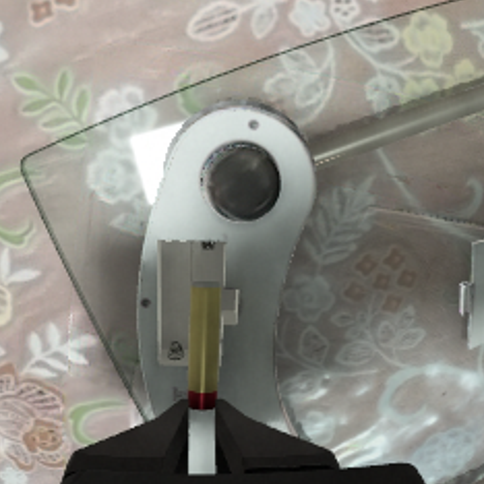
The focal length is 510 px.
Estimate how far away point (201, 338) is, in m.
0.16
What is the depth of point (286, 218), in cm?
16.7
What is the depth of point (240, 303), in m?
0.18
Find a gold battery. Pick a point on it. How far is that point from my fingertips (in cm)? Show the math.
Where the fingertips would meet: pixel (201, 414), depth ~ 16.7 cm
Gold battery: pixel (205, 311), depth ~ 16.2 cm
Ahead = object depth - fingertip depth = 16.2 - 16.7 = -0.5 cm
Right of the fingertips ~ 0.1 cm
Down from the fingertips ~ -3.7 cm
Distance = sqrt(ahead**2 + right**2 + down**2) = sqrt((-0.5)**2 + 0.1**2 + (-3.7)**2) = 3.7 cm
